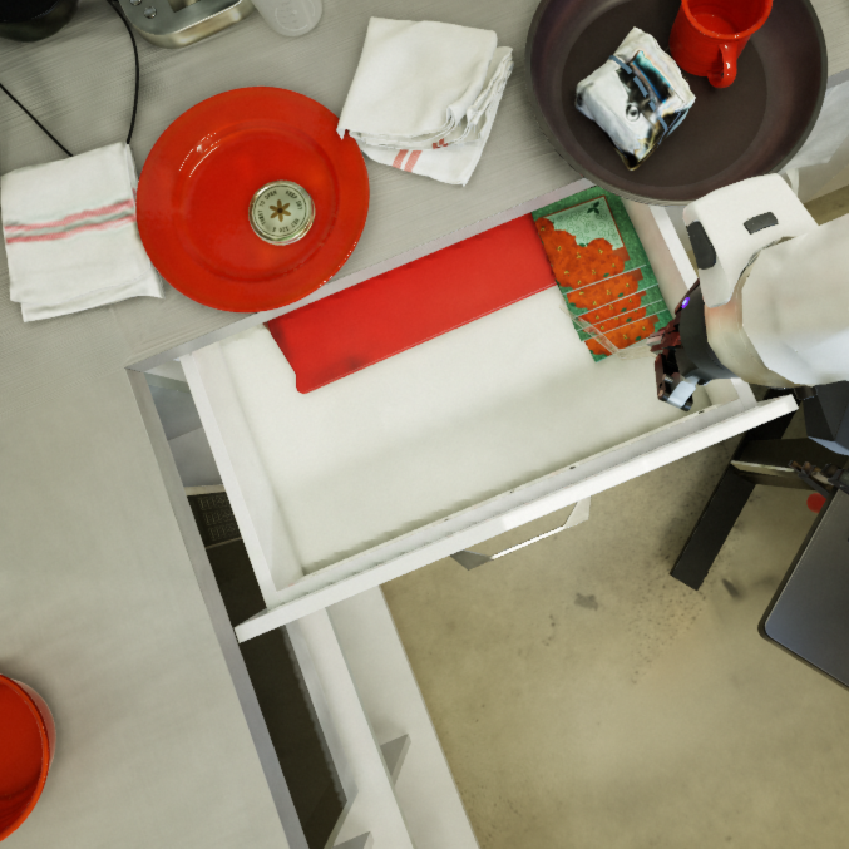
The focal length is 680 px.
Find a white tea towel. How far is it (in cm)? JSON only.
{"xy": [84, 256], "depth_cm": 74.1}
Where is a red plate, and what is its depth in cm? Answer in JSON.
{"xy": [256, 131], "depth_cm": 76.9}
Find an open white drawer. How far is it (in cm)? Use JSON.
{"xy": [523, 423], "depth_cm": 89.9}
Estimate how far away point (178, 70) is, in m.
0.79
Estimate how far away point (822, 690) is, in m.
1.54
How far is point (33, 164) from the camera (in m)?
0.76
